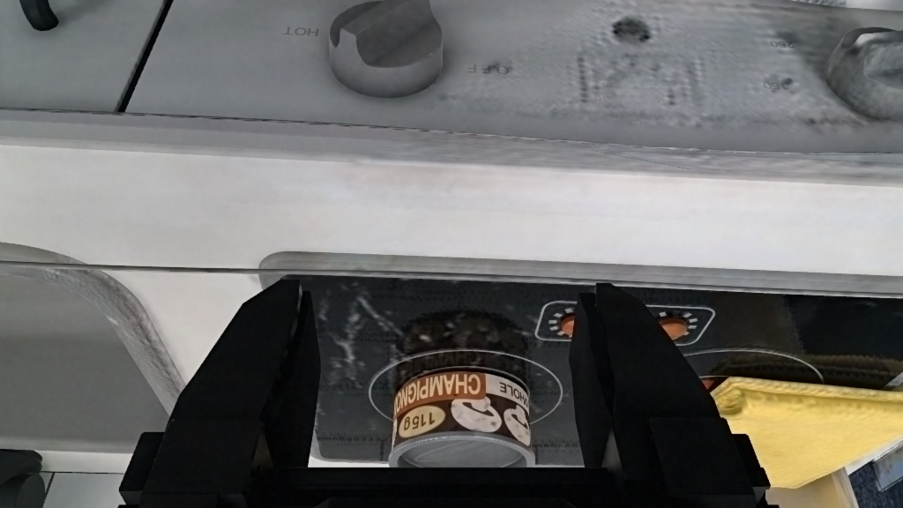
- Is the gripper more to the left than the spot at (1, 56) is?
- no
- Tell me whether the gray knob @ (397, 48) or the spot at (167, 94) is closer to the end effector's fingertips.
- the gray knob @ (397, 48)
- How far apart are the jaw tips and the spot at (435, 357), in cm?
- about 15.6 cm
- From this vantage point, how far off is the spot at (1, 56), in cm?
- about 23.7 cm
